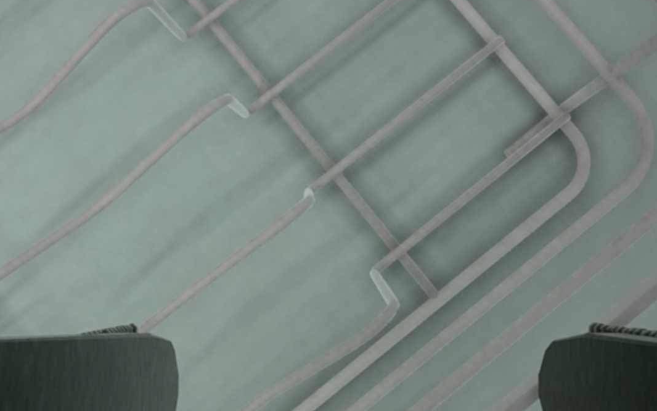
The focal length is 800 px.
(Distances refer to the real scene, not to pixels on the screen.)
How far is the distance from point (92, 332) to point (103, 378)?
0.015 metres

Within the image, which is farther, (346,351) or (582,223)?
(582,223)

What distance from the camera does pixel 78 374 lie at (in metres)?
0.066

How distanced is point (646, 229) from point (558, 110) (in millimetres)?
78

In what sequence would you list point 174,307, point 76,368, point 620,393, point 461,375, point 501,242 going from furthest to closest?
point 501,242
point 174,307
point 461,375
point 620,393
point 76,368

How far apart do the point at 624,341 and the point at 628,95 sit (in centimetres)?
14.2

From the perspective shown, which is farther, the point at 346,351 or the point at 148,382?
the point at 346,351

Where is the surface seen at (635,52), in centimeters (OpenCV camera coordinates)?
(7.5, -3.7, 19.9)

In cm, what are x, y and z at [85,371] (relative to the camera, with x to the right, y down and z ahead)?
(-2.1, 1.4, 6.8)

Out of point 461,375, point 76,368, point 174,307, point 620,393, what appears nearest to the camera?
point 76,368

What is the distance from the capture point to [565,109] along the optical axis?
24.3 centimetres

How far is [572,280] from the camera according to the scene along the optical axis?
17.2 centimetres

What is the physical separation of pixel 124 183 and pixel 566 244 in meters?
0.111

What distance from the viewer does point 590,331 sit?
0.105 meters

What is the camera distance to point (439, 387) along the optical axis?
0.554 ft

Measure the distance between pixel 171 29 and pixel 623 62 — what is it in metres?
0.120

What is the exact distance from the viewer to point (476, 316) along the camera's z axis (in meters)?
0.203

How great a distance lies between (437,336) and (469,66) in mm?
86

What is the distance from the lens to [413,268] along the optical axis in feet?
0.777

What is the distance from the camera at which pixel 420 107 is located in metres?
0.242

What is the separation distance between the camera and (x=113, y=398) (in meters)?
0.077

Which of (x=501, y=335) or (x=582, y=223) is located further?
(x=582, y=223)

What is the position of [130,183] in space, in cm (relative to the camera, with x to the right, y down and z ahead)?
(-4.7, -0.5, 18.9)
